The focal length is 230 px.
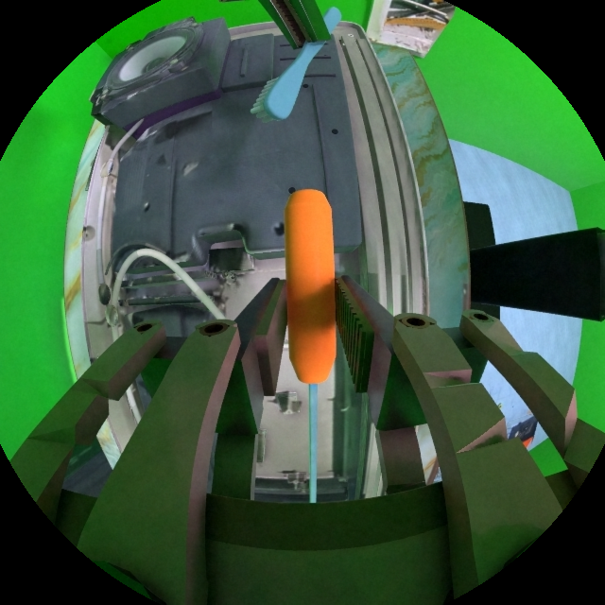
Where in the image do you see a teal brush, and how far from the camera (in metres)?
(273, 104), 0.078 metres

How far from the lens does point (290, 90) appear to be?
81 mm

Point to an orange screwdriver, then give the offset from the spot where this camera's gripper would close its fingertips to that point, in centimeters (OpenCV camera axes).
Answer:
(301, 233), offset (-0.5, -2.8, -1.1)

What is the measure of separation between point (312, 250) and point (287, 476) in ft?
0.963

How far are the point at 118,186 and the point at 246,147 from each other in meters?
0.157

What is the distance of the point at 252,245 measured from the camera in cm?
18.4

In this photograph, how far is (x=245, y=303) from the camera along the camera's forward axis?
22.7 centimetres

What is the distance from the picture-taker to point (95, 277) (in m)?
0.202

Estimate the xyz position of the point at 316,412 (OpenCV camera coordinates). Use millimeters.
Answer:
(7, 60, 116)

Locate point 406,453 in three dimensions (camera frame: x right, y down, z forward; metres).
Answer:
(0.023, 0.034, 0.040)

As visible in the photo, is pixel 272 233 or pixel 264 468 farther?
pixel 264 468

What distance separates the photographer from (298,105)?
0.168 meters

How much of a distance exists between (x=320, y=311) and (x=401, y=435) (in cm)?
6.2

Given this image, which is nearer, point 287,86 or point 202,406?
point 202,406

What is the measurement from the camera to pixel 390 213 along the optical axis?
7.06 inches

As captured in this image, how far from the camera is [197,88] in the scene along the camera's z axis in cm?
14.1

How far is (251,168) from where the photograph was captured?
6.97 inches

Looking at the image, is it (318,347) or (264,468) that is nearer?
(318,347)

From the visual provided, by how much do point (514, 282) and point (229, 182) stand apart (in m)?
0.520
